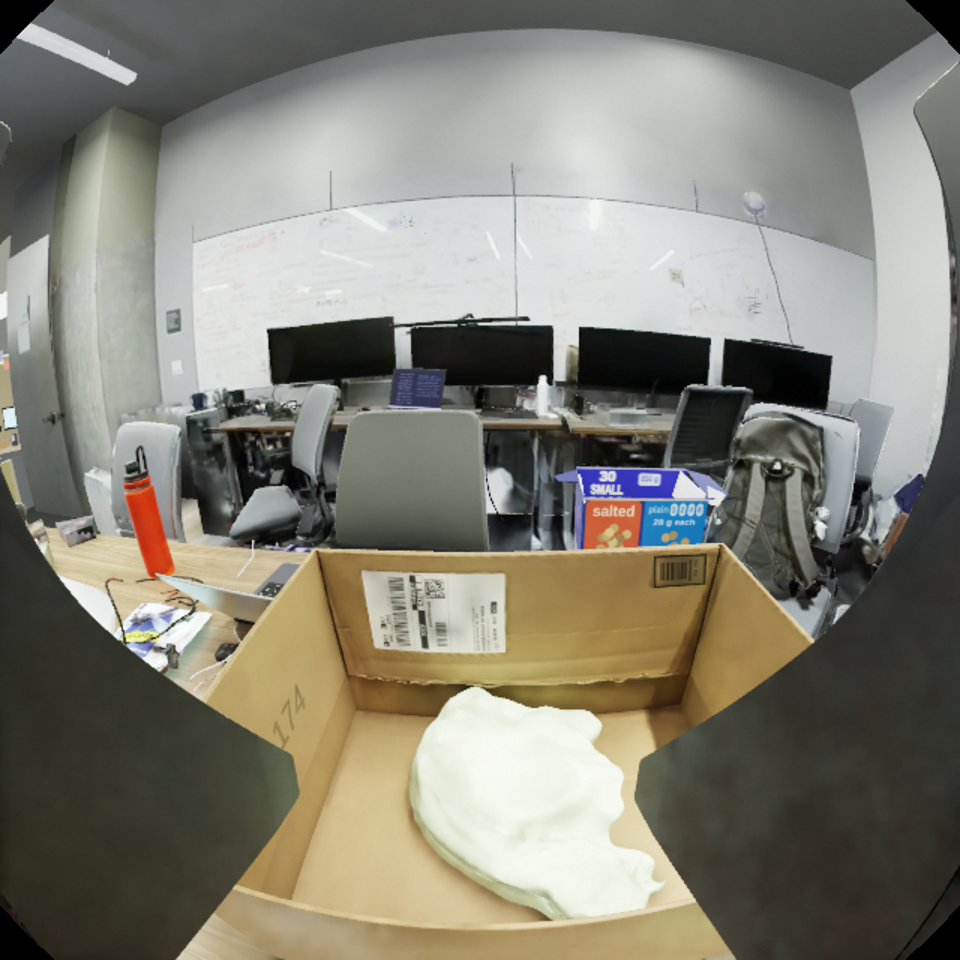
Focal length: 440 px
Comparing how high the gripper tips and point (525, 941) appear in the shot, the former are higher.
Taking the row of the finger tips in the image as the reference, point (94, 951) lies below it.
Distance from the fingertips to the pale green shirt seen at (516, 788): 14.3 inches.
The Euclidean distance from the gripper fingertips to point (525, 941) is 6.4 inches.
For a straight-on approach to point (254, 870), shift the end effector 7.2 inches left and 9.7 inches down.
